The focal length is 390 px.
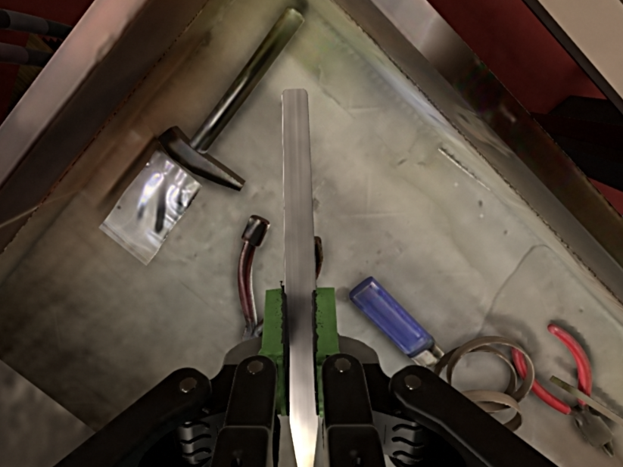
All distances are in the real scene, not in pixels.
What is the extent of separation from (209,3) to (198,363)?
0.26 m

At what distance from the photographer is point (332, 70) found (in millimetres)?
245

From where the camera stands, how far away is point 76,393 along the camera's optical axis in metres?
0.33

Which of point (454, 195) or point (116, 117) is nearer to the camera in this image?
point (116, 117)

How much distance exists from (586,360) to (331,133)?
10.02 inches

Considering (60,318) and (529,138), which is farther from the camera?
(60,318)

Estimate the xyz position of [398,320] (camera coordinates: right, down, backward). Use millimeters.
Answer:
(62, 61, -297)

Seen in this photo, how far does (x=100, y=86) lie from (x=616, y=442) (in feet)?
1.50

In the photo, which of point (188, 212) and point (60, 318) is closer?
point (188, 212)

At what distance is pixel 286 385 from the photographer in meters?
0.13

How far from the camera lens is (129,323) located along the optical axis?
309 mm

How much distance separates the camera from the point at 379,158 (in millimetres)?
266

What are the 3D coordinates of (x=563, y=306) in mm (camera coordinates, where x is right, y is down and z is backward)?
(185, 52, -308)

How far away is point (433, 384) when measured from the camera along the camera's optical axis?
0.11 metres

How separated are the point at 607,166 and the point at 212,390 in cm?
82.8

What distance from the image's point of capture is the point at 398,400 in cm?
10.7

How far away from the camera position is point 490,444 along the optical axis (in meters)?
0.09
